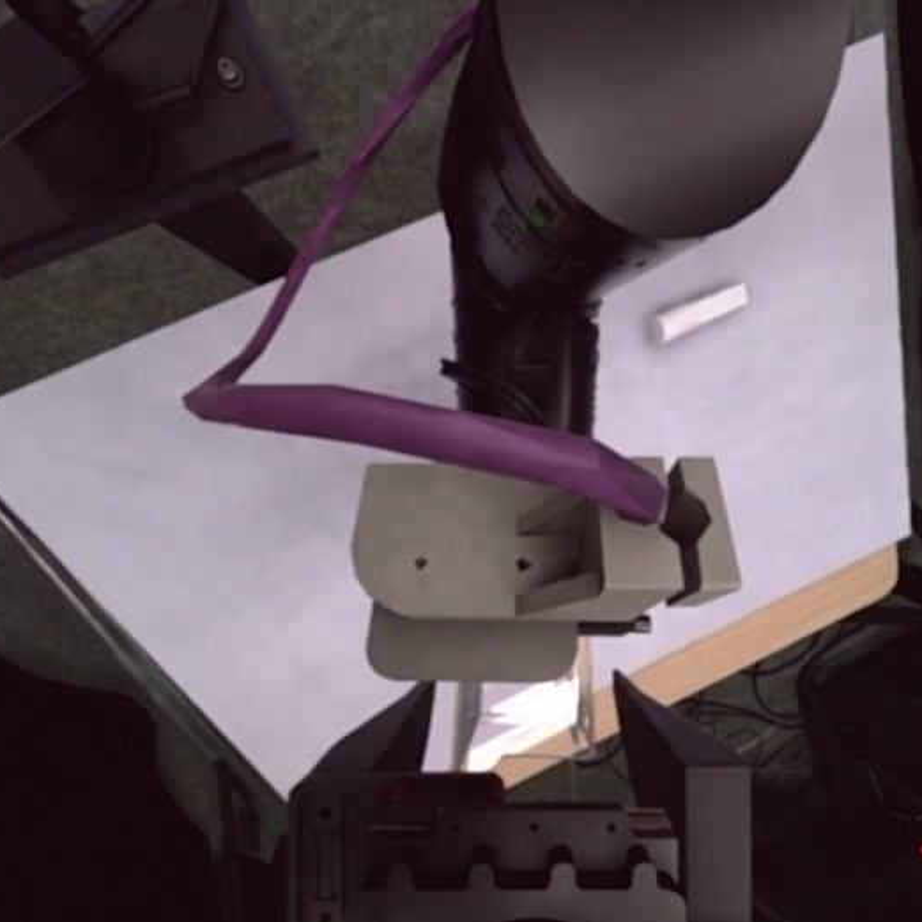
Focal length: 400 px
- Describe the move, relative to the hand, that would put the fingertips at the white tube bottle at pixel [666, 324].
- 0.124 meters right, 0.251 meters up, 0.143 meters forward.
- How much farther forward along the gripper's pointing direction is pixel [264, 685] than the fingertips?
- Roughly 0.189 meters.
- In this picture, pixel [436, 250] is left of the gripper or right?
- Left.
- For the fingers to point straight at pixel [699, 276], how much horizontal and vertical travel is needed?
- 0.162 meters right, 0.302 meters up.
- How far do I shift left or right to line up with pixel [264, 685]?
- 0.248 meters left.
- i need the depth for pixel [699, 276]
- Roughly 0.360 meters.
